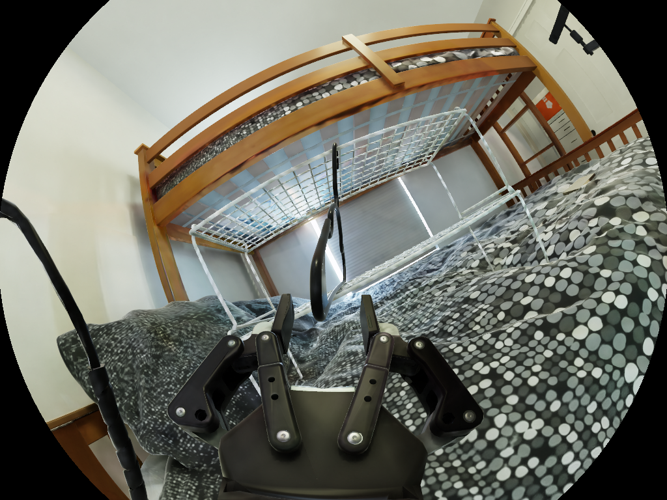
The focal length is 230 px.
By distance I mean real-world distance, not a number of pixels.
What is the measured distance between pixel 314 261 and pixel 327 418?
0.274ft

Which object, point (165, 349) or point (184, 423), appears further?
point (165, 349)

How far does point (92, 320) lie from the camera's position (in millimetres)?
376

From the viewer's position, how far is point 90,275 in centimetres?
42.6

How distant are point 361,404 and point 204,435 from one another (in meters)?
0.070

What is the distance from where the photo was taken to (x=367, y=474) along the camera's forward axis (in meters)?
0.053

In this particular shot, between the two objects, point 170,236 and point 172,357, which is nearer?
point 172,357

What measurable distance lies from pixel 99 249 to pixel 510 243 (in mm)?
1309

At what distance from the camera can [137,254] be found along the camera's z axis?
26.66 inches

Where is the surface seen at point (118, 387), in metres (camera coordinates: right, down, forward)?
(-0.364, 0.232, 0.218)

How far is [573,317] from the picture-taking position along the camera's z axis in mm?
160

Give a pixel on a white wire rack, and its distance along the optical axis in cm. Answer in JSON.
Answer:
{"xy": [459, 227], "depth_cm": 30.9}

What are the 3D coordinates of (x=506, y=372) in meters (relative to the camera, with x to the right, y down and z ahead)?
(0.186, 0.132, 0.176)

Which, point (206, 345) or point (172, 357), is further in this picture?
point (206, 345)

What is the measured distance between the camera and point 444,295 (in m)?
0.495

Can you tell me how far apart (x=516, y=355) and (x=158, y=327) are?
2.031 ft

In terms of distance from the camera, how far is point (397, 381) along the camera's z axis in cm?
26.8

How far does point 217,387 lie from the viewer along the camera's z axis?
9.3cm
